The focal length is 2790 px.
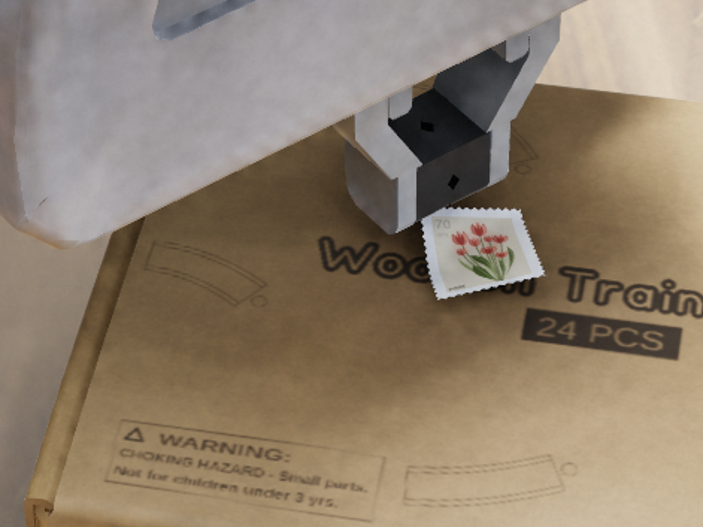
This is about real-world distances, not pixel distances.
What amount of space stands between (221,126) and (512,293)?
0.092m

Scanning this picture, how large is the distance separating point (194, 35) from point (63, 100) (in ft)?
0.088

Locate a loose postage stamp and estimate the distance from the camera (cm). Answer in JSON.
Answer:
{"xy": [467, 262], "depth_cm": 57.1}

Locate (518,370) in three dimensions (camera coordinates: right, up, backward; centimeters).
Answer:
(3.3, -2.1, -55.1)

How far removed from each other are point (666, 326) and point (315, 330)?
0.230ft

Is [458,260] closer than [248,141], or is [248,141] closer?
[248,141]

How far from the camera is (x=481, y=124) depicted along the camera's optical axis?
0.564m

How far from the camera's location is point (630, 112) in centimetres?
61.0

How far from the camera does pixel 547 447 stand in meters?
0.537

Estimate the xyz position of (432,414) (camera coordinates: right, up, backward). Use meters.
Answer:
(0.016, -0.029, -0.543)

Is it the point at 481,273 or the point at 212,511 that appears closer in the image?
the point at 212,511

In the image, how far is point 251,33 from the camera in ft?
1.610

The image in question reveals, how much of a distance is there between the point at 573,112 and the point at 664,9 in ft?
0.477

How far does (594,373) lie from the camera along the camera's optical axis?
0.550 meters

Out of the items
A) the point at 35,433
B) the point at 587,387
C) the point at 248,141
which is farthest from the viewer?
the point at 35,433

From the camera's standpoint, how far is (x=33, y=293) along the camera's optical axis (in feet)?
2.197

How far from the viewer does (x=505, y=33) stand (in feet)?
1.753

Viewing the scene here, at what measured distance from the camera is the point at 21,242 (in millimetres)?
683
